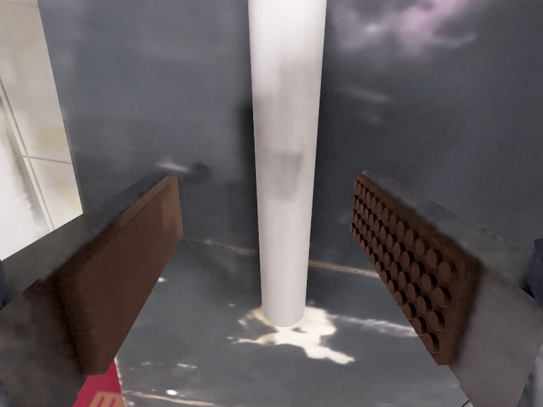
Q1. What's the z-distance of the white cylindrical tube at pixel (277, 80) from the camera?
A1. Roughly 102 mm.

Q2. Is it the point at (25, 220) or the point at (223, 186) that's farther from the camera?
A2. The point at (25, 220) is the more distant one.

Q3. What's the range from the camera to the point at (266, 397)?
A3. Its depth is about 278 mm.

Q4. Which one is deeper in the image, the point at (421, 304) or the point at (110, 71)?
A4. Farther: the point at (110, 71)

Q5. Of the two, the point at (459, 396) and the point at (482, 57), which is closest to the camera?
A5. The point at (482, 57), I think.

